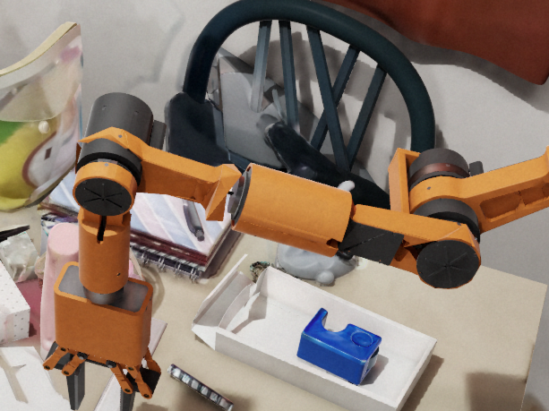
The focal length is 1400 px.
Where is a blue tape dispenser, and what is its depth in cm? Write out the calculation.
Pixel: (347, 347)
Edge pixels: (303, 329), (368, 361)
Span in pixels = √((368 − 303)² + (361 − 329)²) = 72 px
Real span ≈ 8.2 cm
Distance from the camera = focal length × real span ÷ span in pixels = 1400 × 8.2 ÷ 72 = 159.4 cm
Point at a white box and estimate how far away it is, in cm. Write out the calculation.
Pixel: (263, 312)
Edge pixels: (210, 293), (415, 385)
Span in pixels = √((415 − 210)² + (385 − 293)²) = 225 px
Real span ≈ 26.2 cm
Distance from the camera = focal length × real span ÷ span in pixels = 1400 × 26.2 ÷ 225 = 163.0 cm
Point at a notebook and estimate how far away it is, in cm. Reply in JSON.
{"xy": [168, 253], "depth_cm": 163.4}
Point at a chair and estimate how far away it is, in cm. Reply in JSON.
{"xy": [359, 38], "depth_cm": 192.5}
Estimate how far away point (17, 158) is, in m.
1.636
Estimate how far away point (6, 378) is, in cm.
146.1
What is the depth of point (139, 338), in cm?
126.8
